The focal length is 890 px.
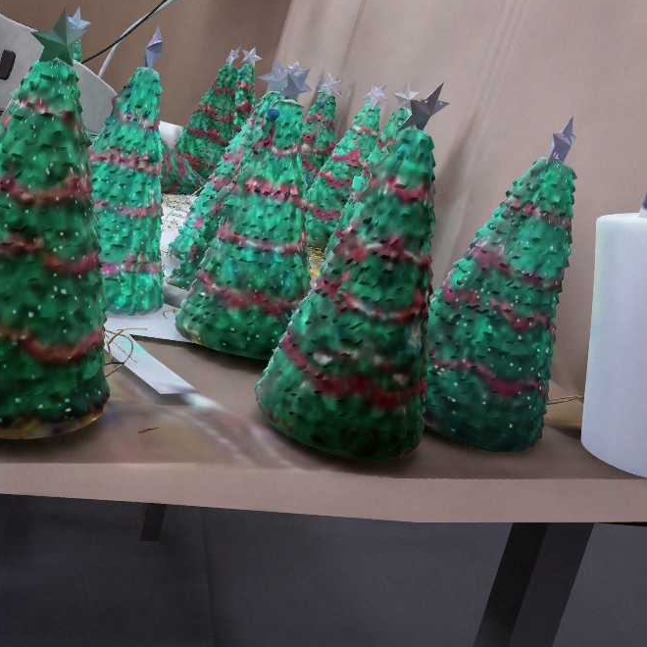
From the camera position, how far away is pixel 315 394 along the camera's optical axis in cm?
48.6

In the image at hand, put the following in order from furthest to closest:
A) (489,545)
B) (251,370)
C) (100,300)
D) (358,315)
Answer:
(489,545), (251,370), (358,315), (100,300)

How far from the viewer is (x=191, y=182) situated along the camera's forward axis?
114.8 cm

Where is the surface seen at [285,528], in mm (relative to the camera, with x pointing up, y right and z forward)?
(-435, -81, 1933)

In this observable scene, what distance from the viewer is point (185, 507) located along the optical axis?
1.901 meters

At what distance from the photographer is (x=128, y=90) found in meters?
0.615

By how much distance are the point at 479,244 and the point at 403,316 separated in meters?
0.101

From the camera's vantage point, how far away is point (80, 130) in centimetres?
41.1

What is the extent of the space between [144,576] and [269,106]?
1.096 meters

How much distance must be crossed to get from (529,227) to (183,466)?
0.837 feet

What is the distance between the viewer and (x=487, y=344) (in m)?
0.547

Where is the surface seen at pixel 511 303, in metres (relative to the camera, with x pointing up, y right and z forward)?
(0.013, 0.114, 0.546)

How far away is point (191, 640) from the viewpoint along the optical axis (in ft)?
4.920

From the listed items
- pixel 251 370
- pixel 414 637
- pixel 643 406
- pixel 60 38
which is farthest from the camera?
pixel 414 637

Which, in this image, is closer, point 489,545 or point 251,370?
point 251,370

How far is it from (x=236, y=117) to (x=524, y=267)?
0.906m

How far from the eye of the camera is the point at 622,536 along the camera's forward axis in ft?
7.667

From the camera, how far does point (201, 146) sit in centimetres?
119.6

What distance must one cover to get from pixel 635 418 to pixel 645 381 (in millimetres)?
24

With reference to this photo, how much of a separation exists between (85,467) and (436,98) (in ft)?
0.863

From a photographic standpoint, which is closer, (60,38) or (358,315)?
(60,38)

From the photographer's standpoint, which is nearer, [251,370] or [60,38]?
[60,38]

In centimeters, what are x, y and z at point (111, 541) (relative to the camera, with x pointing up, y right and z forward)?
(-41.1, -40.2, 170.9)
